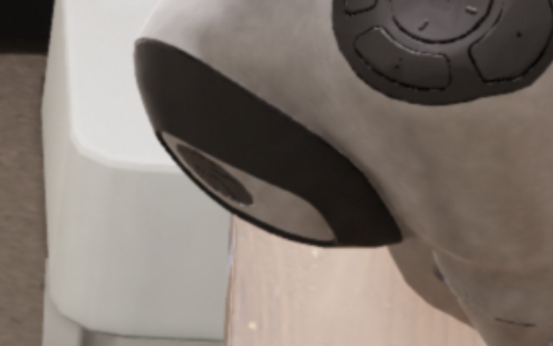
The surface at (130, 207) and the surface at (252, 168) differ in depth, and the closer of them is the surface at (252, 168).
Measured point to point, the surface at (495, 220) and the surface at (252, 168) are 3 inches apart.
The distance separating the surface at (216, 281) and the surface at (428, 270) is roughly 74 inches.
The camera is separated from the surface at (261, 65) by 41 inches.
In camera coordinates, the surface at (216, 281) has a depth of 121 inches.
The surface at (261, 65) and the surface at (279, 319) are 15 inches apart.
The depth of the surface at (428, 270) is 47 inches.
